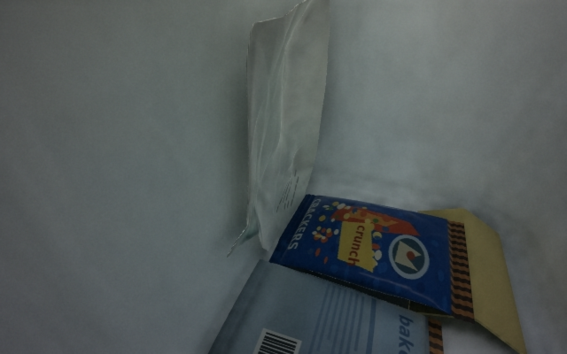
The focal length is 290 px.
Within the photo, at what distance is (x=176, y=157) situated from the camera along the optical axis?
8.3 cm

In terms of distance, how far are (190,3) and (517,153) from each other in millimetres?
206

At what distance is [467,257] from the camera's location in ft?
0.54

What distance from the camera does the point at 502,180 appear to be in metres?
0.19

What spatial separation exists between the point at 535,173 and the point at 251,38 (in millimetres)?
197

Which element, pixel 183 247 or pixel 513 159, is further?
pixel 513 159

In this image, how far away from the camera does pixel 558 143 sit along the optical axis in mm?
167

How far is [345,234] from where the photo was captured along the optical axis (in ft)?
0.57

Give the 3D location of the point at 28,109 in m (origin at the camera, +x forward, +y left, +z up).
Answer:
(0.046, 0.040, 0.011)

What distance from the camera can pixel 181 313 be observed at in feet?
0.34

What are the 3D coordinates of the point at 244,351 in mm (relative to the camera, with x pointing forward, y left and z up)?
(124, 17, -75)

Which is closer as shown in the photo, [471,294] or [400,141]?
[471,294]

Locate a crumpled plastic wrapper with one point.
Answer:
[299, 48]

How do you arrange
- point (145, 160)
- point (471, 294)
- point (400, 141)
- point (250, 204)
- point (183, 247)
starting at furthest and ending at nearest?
point (400, 141) → point (471, 294) → point (250, 204) → point (183, 247) → point (145, 160)

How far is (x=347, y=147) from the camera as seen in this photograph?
0.22 metres

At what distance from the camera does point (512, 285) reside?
168 millimetres

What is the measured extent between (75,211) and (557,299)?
21.5 cm

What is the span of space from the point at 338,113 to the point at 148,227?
0.538 feet
